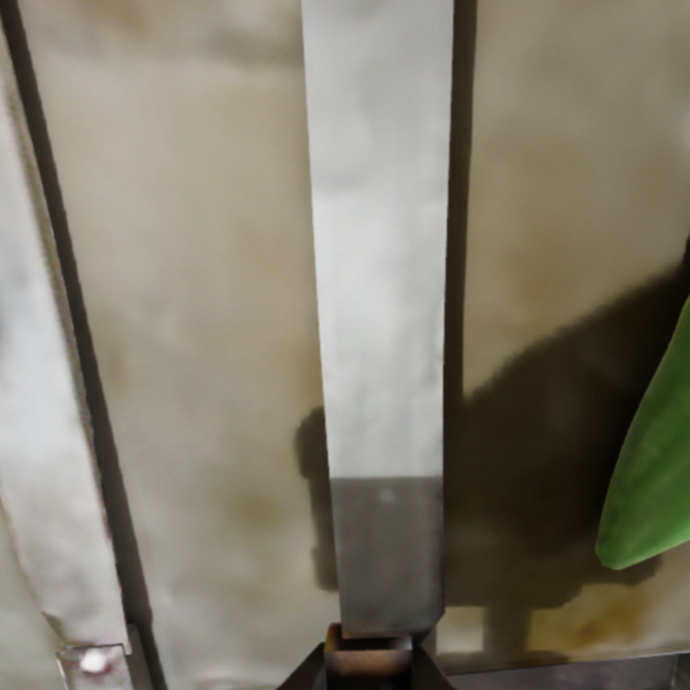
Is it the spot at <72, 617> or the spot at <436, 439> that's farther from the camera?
The spot at <72, 617>.

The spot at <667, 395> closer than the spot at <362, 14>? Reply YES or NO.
NO.

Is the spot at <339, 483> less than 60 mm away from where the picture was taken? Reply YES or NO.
NO.

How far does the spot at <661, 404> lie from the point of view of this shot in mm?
118 mm.

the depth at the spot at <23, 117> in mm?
120 mm.

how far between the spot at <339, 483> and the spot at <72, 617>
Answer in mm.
106 mm.

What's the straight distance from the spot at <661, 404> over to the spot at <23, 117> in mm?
158 mm.

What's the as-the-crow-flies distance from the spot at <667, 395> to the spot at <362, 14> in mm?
103 mm.

